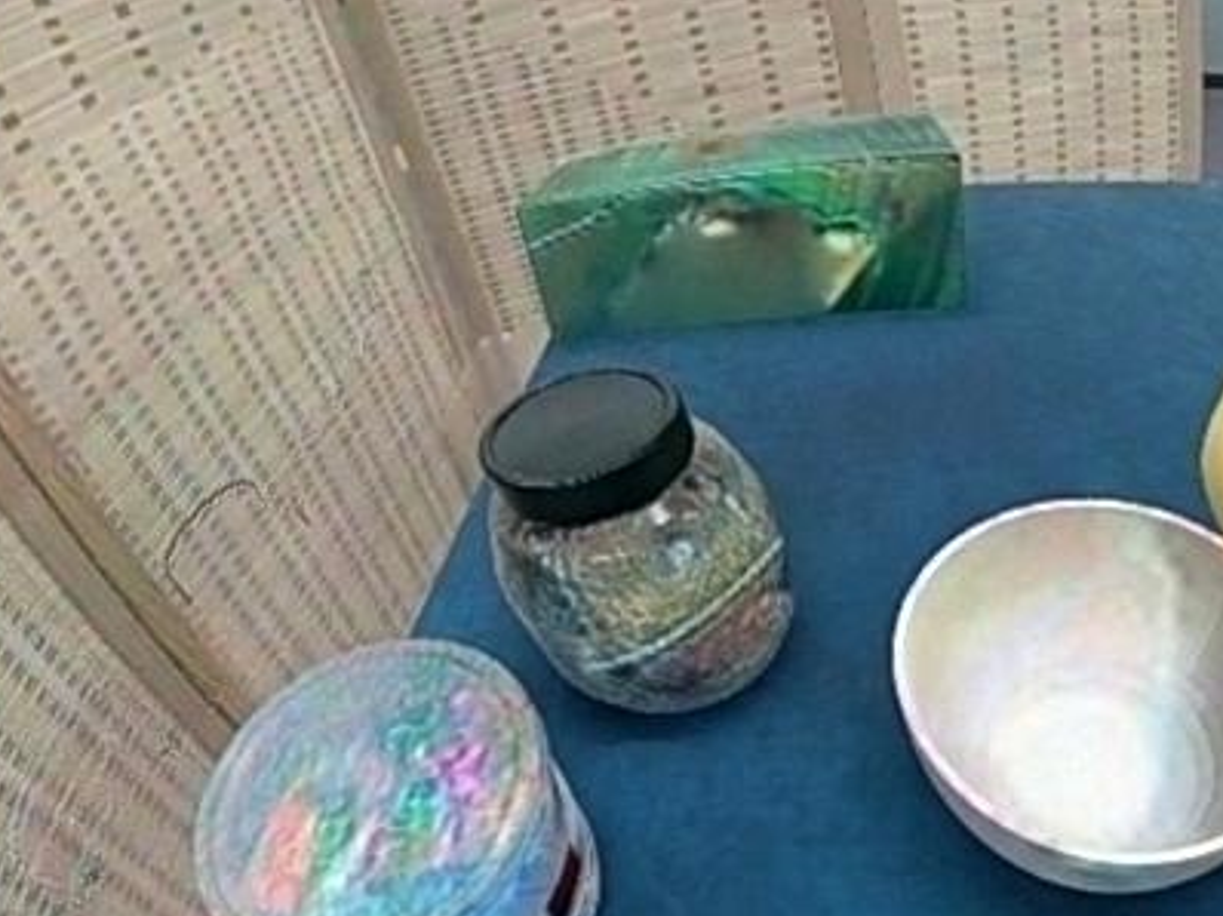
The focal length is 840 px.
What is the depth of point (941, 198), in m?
0.378
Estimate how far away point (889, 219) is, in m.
0.396
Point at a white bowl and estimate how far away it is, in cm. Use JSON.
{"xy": [1150, 637], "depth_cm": 22.6}
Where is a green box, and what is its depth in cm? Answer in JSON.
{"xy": [723, 268], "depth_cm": 44.6}
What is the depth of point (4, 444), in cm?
36.0
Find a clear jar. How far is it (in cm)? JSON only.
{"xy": [674, 567], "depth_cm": 23.6}
